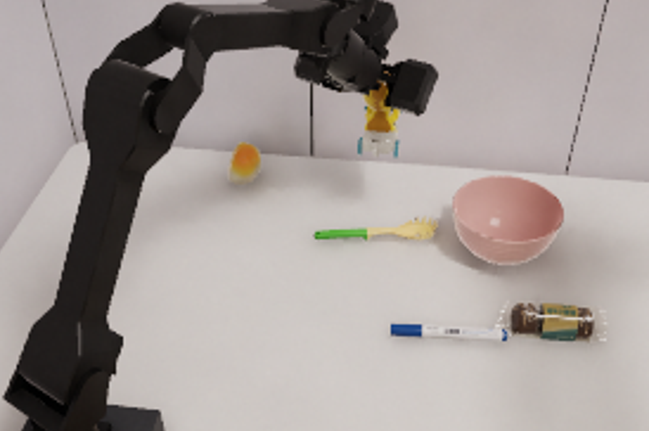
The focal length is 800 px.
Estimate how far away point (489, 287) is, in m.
1.080
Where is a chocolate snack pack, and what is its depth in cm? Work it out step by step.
Pixel: (555, 330)
Edges: (497, 317), (608, 325)
Size in the image = sqrt((608 - 497)^2 + (325 - 317)^2) = 111 px
Physical size: about 13.5 cm
Depth = focal length * physical size / size in the image = 800 * 13.5 / 111 = 97.3 cm
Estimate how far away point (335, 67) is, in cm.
92.6
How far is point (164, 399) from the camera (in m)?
0.947
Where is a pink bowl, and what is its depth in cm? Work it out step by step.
Pixel: (534, 219)
Edges: (455, 220), (563, 220)
Size in the image = 563 - 455 = 108 px
Physical size: about 15.1 cm
Depth = focal length * physical size / size in the image = 800 * 15.1 / 108 = 111.9 cm
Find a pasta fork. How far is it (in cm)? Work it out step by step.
Pixel: (415, 230)
Edges: (317, 231), (437, 226)
Size in the image = sqrt((437 - 317)^2 + (231 - 226)^2) = 120 px
Physical size: about 17.3 cm
Depth = focal length * physical size / size in the image = 800 * 17.3 / 120 = 115.3 cm
